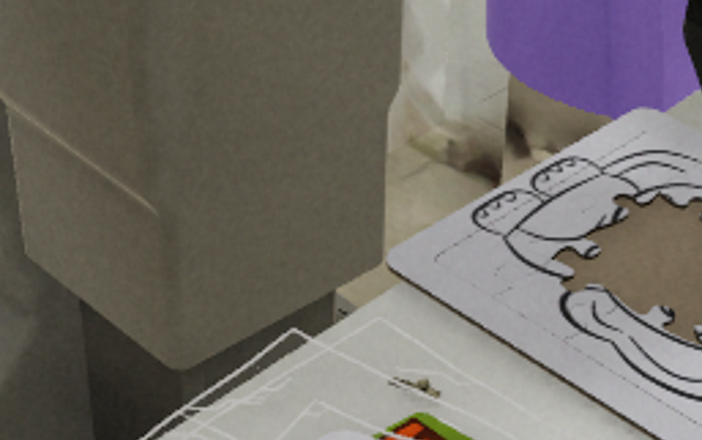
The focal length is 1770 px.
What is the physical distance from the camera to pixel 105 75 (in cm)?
92.8

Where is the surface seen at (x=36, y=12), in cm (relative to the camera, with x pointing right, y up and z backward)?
(-16.3, 10.8, -95.6)

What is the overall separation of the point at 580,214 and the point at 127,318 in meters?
0.536

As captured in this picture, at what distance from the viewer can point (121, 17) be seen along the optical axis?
2.927ft

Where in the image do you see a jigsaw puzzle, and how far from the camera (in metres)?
(468, 263), 0.531 metres

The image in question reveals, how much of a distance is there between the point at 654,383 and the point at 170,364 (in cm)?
57.4

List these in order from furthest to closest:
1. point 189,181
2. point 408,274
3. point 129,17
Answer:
point 189,181 > point 129,17 > point 408,274

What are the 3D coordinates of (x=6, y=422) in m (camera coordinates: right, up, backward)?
(-0.234, -0.139, -1.241)

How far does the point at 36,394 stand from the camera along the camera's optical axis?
125.3cm

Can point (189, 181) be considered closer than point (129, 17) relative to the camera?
No

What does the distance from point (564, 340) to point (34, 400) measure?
805 millimetres

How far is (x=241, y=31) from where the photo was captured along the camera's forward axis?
3.063 feet

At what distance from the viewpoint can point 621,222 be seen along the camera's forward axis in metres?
0.552

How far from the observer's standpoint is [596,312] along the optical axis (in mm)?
512

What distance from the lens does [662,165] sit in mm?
575

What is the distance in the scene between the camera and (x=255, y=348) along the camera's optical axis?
1091mm

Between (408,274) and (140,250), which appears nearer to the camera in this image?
(408,274)

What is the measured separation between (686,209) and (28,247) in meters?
0.627
